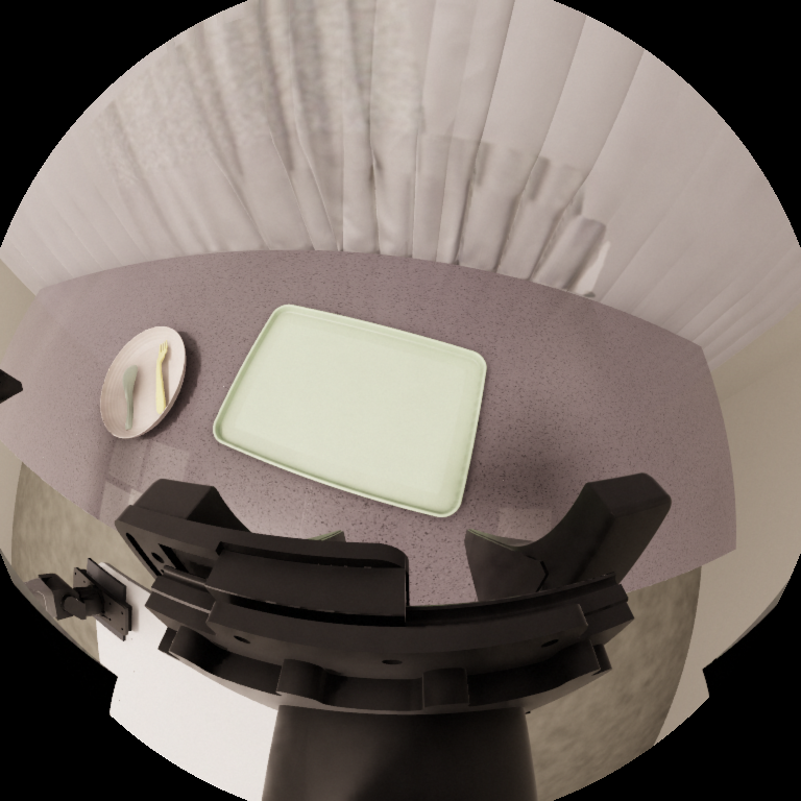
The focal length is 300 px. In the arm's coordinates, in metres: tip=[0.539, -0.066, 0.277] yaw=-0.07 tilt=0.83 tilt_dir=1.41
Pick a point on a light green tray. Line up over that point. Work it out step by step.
Light green tray: at (416, 402)
Where the gripper would land: (389, 528)
Offset right in the picture ≈ 0.039 m
Offset up in the picture ≈ 0.177 m
Picture right, in the arm's axes = (cos(yaw), sin(yaw)) = (cos(-0.07), sin(-0.07)) = (0.998, -0.070)
Picture up, in the arm's axes = (-sin(yaw), cos(yaw)) = (0.070, 0.998)
Move = offset right * picture right + offset up * picture up = 0.039 * (0.998, -0.070) + 0.177 * (0.070, 0.998) = (0.051, 0.174) m
New position = tip + move = (0.539, -0.066) + (0.051, 0.174) = (0.590, 0.108) m
Distance to move = sqrt(0.051^2 + 0.174^2) = 0.181 m
Lined up before moving (within 0.02 m)? 0.181 >= 0.02, so no
